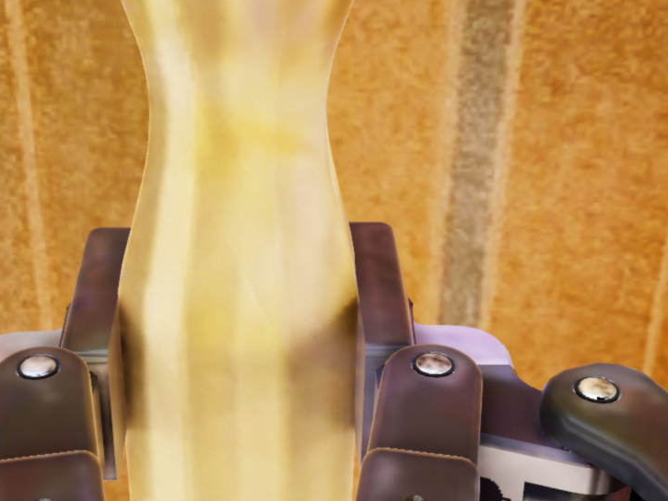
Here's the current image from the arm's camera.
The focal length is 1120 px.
- What's the depth of the foosball rod handle at pixel (246,39) in this frame?
- ~12.9 centimetres
- What's the depth of the surface at (22,150) in this frame?
- ~100.7 centimetres
- How far off is the surface at (45,150) from the foosball rod handle at pixel (246,39)?
- ~91.7 centimetres
- Measure the surface at (359,233) to the surface at (22,150), straight line.
- ~89.0 centimetres
- Depth to the surface at (581,164), please.
- ~105.9 centimetres
- How far off is the surface at (359,233) from whoever took this picture?
- ~17.0 centimetres
- What distance separates the surface at (25,85) from the camera?
- ~97.7 centimetres
